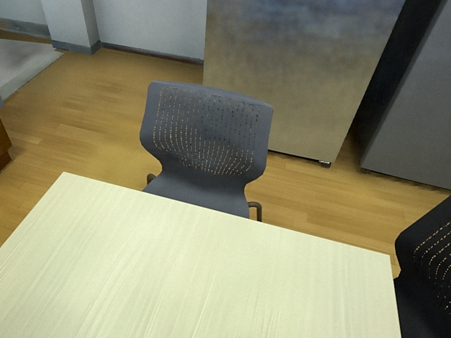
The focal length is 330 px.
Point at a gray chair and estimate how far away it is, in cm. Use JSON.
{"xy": [227, 191], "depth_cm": 129.7}
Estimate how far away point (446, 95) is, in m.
1.503
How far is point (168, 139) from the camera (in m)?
1.201
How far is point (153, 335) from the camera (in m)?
0.665
